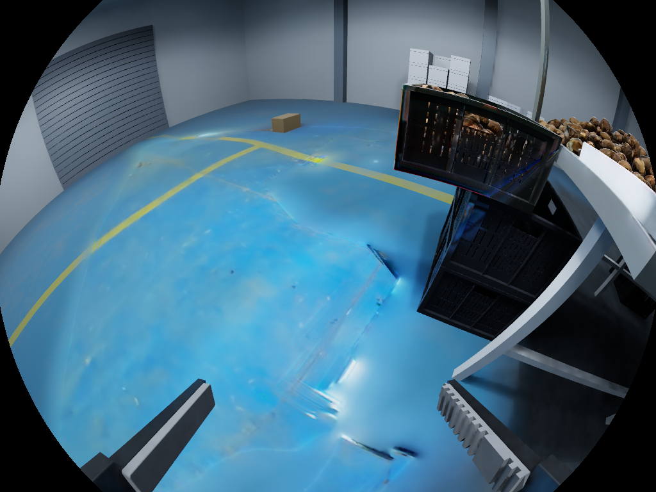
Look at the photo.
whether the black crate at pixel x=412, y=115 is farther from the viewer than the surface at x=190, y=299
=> no
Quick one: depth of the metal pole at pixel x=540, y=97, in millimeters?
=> 361 millimeters
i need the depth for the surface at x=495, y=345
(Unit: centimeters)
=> 47.5 centimeters
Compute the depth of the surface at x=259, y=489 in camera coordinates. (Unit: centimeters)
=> 39.9 centimeters
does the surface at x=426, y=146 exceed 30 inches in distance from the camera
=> no
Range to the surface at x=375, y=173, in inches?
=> 71.2 inches
